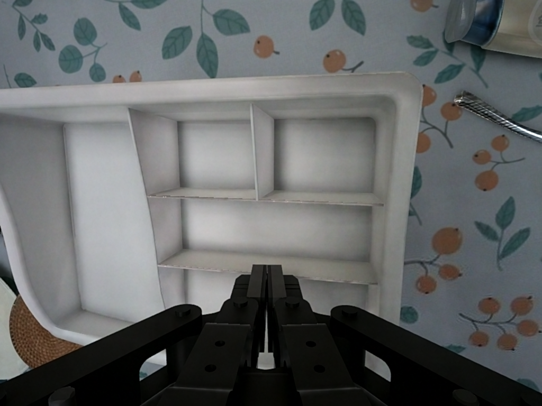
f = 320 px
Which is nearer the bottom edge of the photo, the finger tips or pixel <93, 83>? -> the finger tips
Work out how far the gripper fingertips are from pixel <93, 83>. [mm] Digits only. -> 404
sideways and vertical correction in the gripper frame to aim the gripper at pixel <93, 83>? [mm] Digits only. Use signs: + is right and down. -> -227, -147
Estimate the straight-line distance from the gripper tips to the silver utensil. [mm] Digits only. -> 307
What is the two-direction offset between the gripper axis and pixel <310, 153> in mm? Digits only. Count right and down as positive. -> 24, -62
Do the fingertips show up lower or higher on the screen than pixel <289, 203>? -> lower
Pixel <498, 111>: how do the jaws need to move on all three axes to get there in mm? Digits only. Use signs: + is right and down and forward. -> 232, -100, 195
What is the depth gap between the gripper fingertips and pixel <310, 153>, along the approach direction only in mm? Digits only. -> 43
